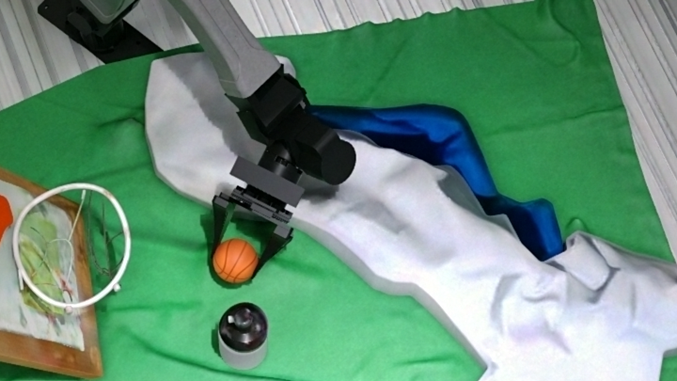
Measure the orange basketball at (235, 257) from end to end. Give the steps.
Physical size ≈ 5.9 cm
Edges: (235, 238), (235, 283)
Size in pixels = 283 - 238 = 45 px
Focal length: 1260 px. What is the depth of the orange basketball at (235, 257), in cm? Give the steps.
Distance from the camera = focal length · physical size / size in pixels = 1260 · 5.9 / 45 = 165.2 cm
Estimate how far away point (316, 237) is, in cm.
174.5
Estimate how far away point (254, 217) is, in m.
1.75
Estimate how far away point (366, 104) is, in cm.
181.7
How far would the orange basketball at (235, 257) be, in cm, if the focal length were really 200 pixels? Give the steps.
Distance from the camera = focal length · physical size / size in pixels = 200 · 5.9 / 45 = 26.2 cm
